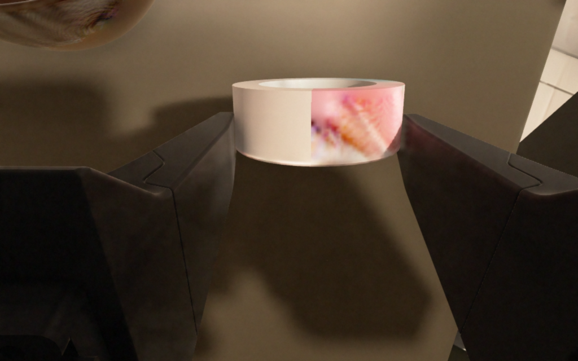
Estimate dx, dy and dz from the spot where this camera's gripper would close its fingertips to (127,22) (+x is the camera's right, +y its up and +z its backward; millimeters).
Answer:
(-74, 52, -55)

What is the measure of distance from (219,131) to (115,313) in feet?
0.165

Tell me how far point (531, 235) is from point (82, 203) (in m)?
0.063

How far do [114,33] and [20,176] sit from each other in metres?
0.155

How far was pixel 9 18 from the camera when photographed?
0.435 ft

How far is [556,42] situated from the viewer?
3.727 feet

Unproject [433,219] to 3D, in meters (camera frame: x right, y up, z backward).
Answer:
(0.033, -0.009, -0.093)

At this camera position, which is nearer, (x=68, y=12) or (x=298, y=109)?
(x=298, y=109)

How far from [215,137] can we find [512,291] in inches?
2.49

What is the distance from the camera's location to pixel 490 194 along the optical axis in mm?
72

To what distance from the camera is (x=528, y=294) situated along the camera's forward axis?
2.53 inches

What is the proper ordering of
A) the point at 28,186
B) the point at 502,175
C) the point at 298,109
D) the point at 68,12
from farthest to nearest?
the point at 68,12 → the point at 298,109 → the point at 502,175 → the point at 28,186

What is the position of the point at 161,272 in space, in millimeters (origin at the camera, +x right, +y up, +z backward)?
(-19, -14, -61)

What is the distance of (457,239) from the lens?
8.4 centimetres

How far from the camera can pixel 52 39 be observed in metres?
0.154

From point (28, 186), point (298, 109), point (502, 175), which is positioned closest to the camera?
point (28, 186)

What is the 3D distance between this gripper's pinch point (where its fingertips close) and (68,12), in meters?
0.096

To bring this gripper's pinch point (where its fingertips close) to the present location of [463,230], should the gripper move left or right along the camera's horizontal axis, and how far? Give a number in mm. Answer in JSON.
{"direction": "right", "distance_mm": 28}

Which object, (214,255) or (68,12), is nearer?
(214,255)

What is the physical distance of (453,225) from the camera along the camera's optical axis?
85 mm

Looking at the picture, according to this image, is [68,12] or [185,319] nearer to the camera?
[185,319]

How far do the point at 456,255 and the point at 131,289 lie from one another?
6.4 centimetres

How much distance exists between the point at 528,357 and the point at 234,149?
3.06 inches

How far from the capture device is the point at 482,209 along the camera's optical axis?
0.245 feet

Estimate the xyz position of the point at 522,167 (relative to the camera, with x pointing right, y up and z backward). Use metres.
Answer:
(0.042, 0.002, -0.073)

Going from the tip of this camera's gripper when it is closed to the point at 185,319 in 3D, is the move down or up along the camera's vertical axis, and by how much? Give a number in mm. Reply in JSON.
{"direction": "down", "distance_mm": 39}

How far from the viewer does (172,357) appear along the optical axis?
0.069m
